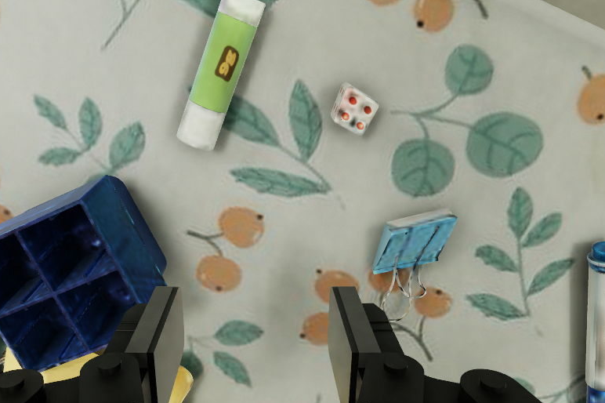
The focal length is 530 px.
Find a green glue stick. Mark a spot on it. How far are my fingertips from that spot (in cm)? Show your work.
Where the fingertips would meet: pixel (255, 323), depth ≈ 15.3 cm
Green glue stick: pixel (232, 54), depth ≈ 22.0 cm
Forward = object depth − fingertip depth = 22.0 − 15.3 = 6.7 cm
Right of the fingertips ≈ -1.1 cm
Down from the fingertips ≈ -10.0 cm
Distance = √(forward² + right² + down²) = √(6.7² + (-1.1)² + (-10.0)²) = 12.1 cm
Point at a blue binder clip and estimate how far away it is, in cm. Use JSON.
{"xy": [393, 252], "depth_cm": 26.0}
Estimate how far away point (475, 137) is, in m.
0.249
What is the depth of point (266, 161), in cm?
25.5
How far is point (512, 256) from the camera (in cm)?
27.1
